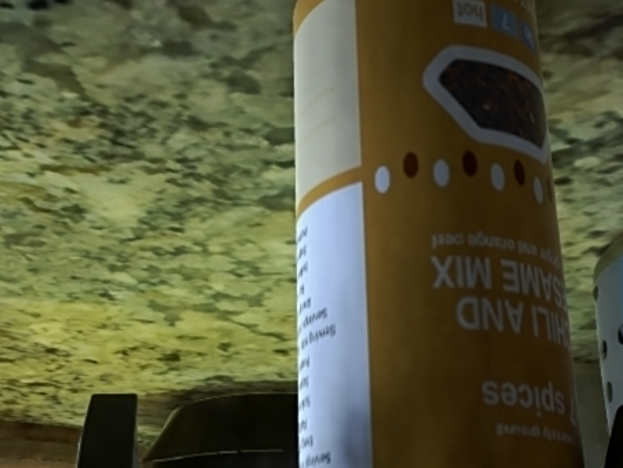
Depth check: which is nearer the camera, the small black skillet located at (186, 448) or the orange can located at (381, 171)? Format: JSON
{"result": "orange can"}

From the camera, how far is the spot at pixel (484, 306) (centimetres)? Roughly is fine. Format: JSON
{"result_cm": 16}

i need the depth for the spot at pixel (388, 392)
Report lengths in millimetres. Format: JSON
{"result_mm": 152}

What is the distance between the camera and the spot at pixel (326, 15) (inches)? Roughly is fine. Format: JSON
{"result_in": 7}

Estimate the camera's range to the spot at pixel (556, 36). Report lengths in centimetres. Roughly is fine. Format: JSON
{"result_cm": 22}

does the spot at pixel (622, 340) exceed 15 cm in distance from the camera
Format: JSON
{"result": true}

